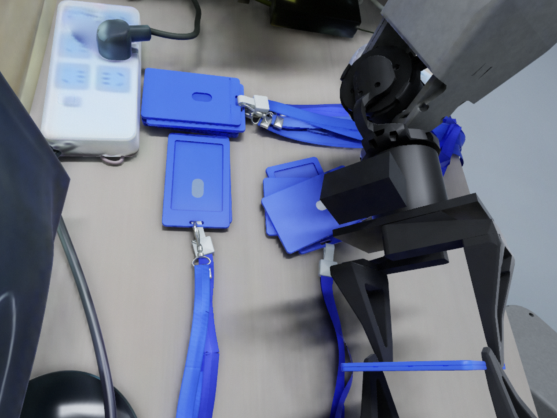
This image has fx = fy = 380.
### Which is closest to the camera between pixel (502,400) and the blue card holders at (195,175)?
Pixel (502,400).

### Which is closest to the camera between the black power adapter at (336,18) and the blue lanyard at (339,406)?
The blue lanyard.

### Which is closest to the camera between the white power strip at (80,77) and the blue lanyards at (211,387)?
The blue lanyards.

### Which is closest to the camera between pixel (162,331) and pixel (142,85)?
Pixel (162,331).

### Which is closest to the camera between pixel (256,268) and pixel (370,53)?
Pixel (370,53).

